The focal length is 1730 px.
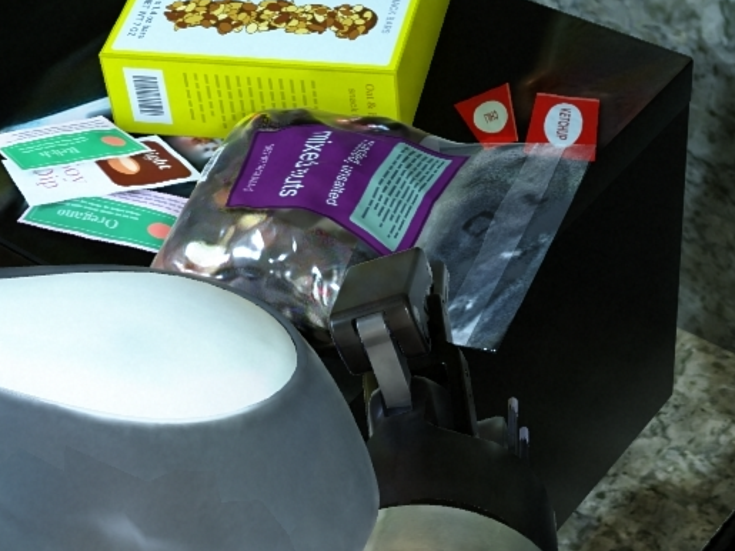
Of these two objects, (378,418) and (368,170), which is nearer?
(378,418)

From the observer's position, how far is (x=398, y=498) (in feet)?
1.629

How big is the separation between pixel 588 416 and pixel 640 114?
0.192 m

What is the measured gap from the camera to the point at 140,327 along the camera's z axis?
34.4 cm

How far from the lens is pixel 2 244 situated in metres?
0.847

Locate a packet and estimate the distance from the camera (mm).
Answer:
(83, 214), 851 mm

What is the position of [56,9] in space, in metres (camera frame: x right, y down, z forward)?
(-0.180, -0.154, 0.989)

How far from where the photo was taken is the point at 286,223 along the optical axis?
75.1 centimetres

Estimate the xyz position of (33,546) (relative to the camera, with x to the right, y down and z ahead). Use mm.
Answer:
(-62, 50, 318)

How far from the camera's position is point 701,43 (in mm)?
1022

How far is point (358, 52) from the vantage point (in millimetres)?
849

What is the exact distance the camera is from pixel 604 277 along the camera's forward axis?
92.4cm

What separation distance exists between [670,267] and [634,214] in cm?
8.3

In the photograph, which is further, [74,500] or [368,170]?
[368,170]

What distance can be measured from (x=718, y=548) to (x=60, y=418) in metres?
0.701

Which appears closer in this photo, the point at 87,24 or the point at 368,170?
the point at 368,170

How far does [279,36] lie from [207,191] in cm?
11.9

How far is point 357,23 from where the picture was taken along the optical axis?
867mm
